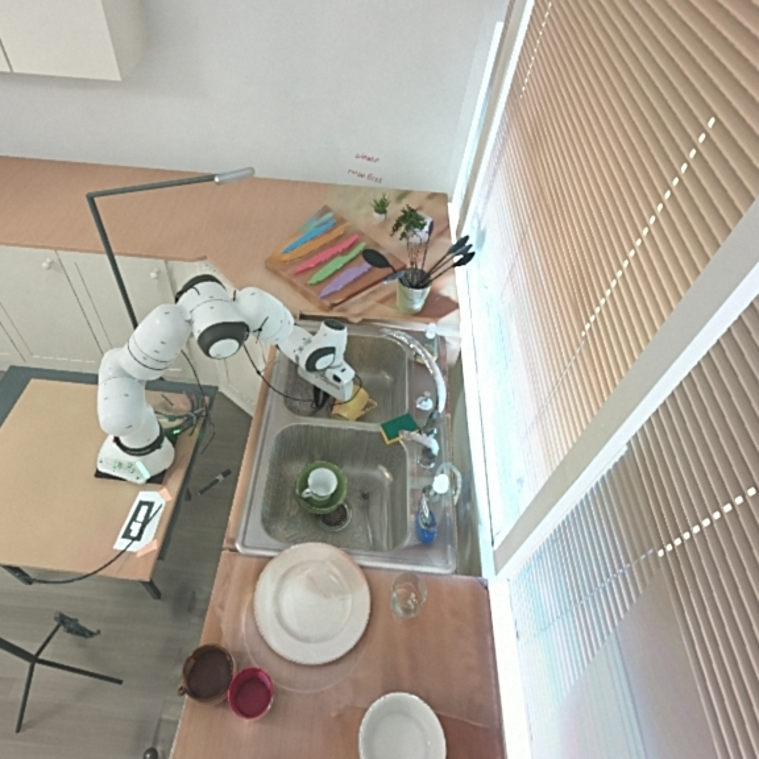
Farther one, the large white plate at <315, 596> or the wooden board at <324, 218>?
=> the wooden board
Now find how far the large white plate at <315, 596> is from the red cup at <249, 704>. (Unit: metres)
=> 0.252 metres
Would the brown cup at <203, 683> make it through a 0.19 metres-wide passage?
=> yes
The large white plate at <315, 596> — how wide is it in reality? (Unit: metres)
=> 0.266 metres
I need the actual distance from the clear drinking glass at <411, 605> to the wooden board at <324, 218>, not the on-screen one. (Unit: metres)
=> 1.559 metres
